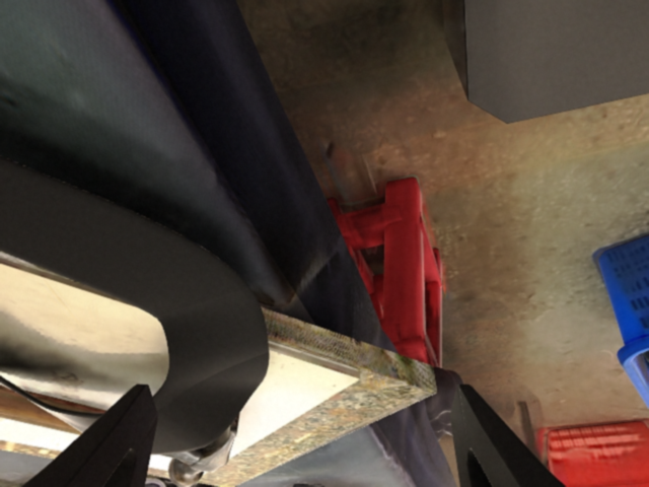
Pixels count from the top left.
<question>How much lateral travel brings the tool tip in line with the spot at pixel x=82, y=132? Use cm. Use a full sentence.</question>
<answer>The TCP must translate sideways to align with the spot at pixel x=82, y=132, by 9.4 cm to the left.</answer>
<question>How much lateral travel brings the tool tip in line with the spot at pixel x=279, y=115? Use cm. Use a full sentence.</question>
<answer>The TCP must translate sideways to align with the spot at pixel x=279, y=115, by 2.3 cm to the left.</answer>
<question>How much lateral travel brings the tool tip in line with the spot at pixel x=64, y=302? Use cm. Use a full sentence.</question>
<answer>The TCP must translate sideways to align with the spot at pixel x=64, y=302, by 13.0 cm to the left.</answer>
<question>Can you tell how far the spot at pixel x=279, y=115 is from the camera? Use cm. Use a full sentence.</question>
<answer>The distance between the camera and the spot at pixel x=279, y=115 comes out to 29.4 cm.</answer>
